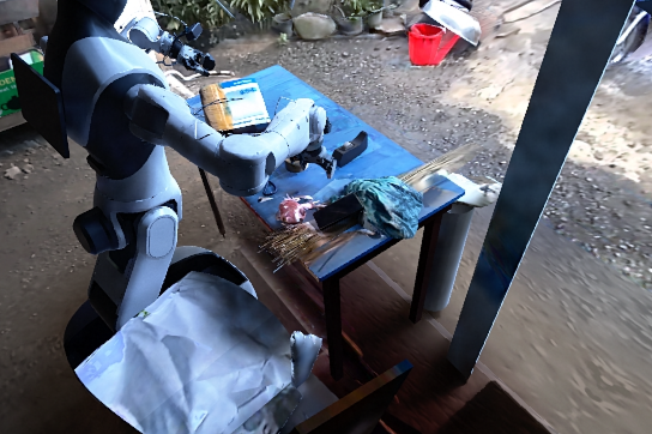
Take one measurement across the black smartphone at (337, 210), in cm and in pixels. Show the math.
Physical size ≈ 15.0 cm
Endpoints: (316, 221), (359, 200)
Apparent size = √((359 - 316)² + (221 - 200)²) = 48 px
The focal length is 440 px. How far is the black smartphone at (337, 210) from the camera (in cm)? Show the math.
Depth = focal length · physical size / apparent size = 440 · 15.0 / 48 = 137.5 cm
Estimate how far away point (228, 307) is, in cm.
146.8
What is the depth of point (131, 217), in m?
1.389
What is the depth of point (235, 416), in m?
1.217
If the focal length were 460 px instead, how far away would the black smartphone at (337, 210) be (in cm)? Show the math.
Depth = focal length · physical size / apparent size = 460 · 15.0 / 48 = 143.8 cm
